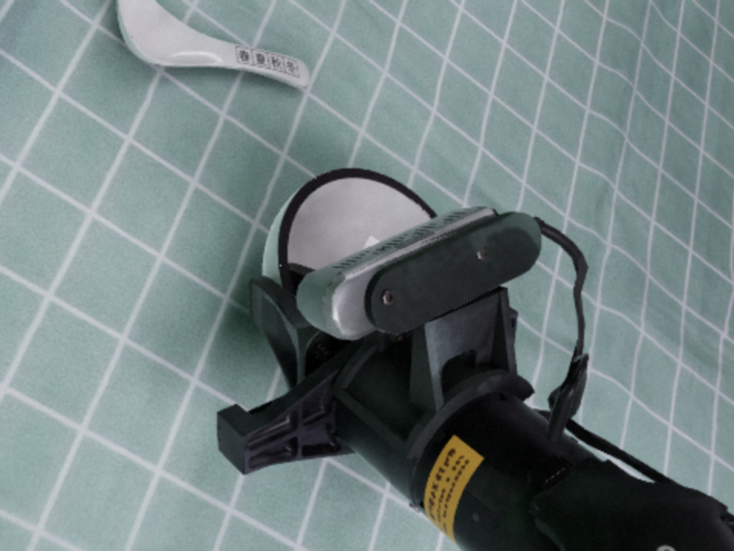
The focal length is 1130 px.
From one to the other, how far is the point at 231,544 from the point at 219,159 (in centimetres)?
19.2

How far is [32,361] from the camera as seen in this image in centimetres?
47.4

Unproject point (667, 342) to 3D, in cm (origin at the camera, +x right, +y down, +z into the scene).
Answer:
(19.5, 4.3, 74.2)

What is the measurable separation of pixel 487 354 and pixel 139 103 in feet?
0.758

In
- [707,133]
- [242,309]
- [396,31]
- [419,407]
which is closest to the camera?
[419,407]

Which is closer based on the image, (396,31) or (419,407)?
(419,407)

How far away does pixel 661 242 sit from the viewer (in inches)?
30.66

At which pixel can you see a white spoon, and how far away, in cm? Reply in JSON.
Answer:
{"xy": [178, 40], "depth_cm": 57.6}

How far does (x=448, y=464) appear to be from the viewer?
40.3 cm

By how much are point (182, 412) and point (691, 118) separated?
0.508 m

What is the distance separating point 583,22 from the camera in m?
0.811

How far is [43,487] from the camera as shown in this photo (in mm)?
459

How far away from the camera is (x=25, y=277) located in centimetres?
48.5

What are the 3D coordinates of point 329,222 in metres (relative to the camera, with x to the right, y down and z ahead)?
(-0.019, -0.027, 0.572)

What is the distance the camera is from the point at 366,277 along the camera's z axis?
1.247 feet

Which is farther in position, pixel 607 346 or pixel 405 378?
pixel 607 346

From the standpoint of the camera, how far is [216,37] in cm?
59.5

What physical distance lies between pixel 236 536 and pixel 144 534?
4.5 centimetres
